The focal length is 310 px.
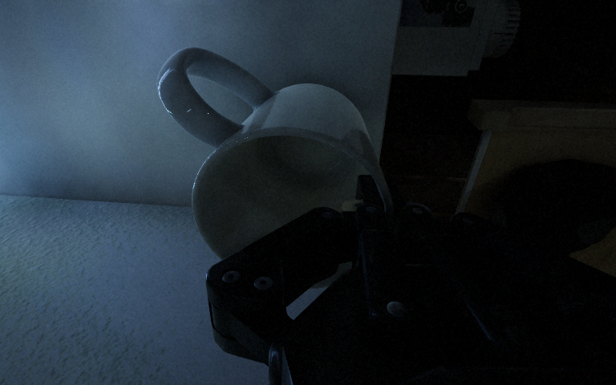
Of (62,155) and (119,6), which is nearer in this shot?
(119,6)

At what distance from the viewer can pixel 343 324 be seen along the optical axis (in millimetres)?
78

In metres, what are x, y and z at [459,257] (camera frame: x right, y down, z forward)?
(0.045, 0.019, 0.092)

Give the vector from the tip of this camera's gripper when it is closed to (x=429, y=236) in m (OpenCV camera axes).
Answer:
(0.004, 0.015, -0.070)

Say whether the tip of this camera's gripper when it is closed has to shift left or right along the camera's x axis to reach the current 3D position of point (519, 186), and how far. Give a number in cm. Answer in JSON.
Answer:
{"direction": "right", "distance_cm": 18.5}

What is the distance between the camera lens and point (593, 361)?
0.234 feet

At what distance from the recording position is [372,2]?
0.189 metres

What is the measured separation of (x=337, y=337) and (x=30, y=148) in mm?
334

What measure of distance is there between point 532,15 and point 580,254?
0.732 metres

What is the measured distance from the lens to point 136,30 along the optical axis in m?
0.213

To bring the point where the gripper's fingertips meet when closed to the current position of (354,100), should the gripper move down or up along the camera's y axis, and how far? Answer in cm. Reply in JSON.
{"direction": "up", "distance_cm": 6.5}

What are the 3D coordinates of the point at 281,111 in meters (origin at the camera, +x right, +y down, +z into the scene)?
(-0.012, -0.036, 0.140)

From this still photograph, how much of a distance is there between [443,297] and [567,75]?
43.95 inches

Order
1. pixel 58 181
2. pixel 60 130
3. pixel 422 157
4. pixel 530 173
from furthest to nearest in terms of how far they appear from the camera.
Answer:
1. pixel 422 157
2. pixel 530 173
3. pixel 58 181
4. pixel 60 130

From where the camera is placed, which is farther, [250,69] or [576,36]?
[576,36]

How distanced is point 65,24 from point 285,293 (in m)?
0.244

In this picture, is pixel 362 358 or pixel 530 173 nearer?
pixel 362 358

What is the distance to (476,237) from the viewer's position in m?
0.113

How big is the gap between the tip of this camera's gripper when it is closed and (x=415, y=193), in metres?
0.540

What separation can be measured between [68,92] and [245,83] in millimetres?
168

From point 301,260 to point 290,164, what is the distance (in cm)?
13.2

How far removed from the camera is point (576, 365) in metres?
0.070

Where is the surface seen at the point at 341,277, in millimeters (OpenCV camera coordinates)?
(10, 26, 97)

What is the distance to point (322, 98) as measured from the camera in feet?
0.541

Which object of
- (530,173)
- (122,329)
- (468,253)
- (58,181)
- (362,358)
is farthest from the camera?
(530,173)

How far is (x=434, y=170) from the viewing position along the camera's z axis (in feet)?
2.483

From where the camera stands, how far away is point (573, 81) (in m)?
0.889
